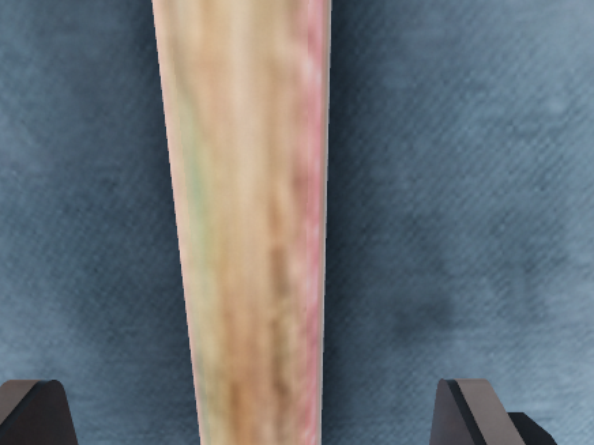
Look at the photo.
Question: To center the spot at (263,26) on the gripper's axis, what sideways and vertical motion is required?
Answer: 0.004 m right, 0.061 m up.

Question: Vertically, in the tool's frame, how far is it from the tool tip's line to the wooden stick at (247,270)?
Answer: 0.027 m up.

Question: Should you shift left or right to be lined up with the spot at (330,142)?
Answer: Right.

Question: Ignoring left-right and up-down, how far ahead of the fingers along the gripper's pointing direction is the wooden stick?
Answer: 0.005 m.

Question: Looking at the wrist camera feed, what's the up/down separation between the spot at (330,142) and the gripper's pointing line?
Answer: 0.042 m up.

